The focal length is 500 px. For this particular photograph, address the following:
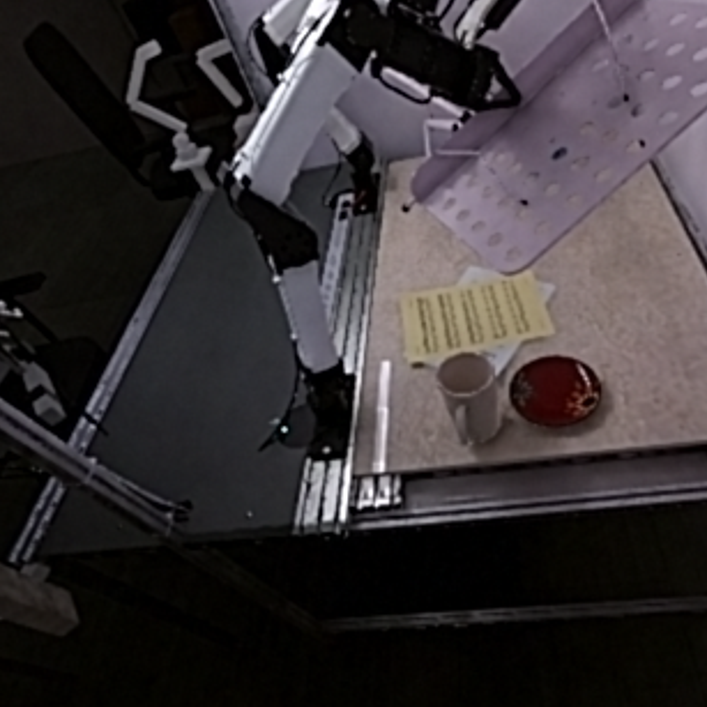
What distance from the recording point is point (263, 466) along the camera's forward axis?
3.087ft

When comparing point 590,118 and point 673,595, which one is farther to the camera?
point 673,595

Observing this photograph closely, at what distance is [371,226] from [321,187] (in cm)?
30.8

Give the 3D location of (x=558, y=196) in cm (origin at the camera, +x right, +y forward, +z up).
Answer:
(24.5, 57.0, 17.5)

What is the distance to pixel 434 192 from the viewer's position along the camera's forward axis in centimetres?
74.9

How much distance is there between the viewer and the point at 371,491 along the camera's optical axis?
846 millimetres

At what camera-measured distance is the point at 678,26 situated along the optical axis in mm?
598

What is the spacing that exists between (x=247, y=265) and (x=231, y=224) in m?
0.25

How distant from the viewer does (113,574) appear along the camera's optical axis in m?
1.82

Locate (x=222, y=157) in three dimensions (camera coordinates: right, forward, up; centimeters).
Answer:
(-58.9, 277.6, 92.5)

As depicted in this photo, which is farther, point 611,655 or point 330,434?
point 611,655

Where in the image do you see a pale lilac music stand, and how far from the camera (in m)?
(528, 141), 0.667 m

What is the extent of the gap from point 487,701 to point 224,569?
773 mm

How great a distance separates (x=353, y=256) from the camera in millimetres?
1329

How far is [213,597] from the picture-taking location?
1.63 metres

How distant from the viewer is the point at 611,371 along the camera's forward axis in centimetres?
83.0

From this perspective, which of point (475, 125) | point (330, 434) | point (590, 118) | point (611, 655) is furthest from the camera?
point (611, 655)

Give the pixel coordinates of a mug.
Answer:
[459, 371]

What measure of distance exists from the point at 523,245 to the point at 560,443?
37.2 cm
